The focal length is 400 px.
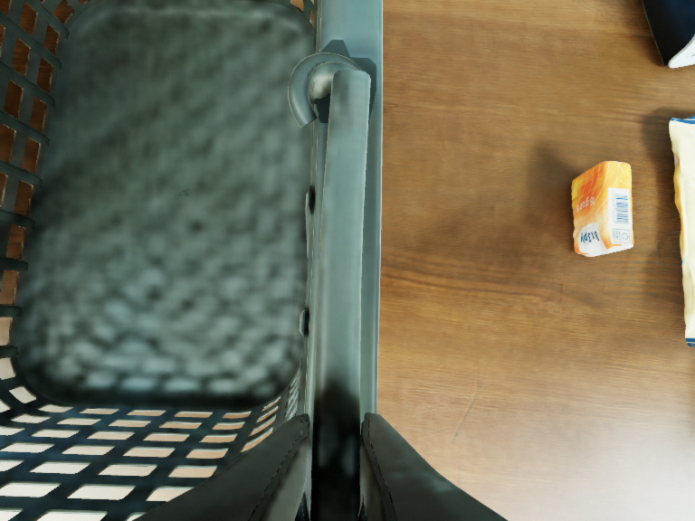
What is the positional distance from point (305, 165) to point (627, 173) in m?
0.27

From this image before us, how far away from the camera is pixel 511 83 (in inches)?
15.81

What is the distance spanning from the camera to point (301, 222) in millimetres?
348

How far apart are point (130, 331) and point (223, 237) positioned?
108mm

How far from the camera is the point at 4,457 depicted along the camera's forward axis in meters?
0.22

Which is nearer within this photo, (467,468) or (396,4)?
(467,468)

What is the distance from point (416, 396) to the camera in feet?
1.16

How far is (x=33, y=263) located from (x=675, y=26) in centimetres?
61.0

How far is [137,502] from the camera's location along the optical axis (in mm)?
178

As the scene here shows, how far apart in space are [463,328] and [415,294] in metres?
0.05

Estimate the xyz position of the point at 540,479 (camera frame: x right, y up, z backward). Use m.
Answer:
(0.165, -0.188, -0.345)

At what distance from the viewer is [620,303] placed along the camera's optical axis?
14.53 inches

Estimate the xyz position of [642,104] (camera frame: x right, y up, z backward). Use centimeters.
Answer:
(29.2, 15.5, -40.0)

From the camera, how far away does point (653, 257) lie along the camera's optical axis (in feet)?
1.23

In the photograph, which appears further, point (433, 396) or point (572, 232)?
point (572, 232)

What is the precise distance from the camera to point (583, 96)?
40.0cm

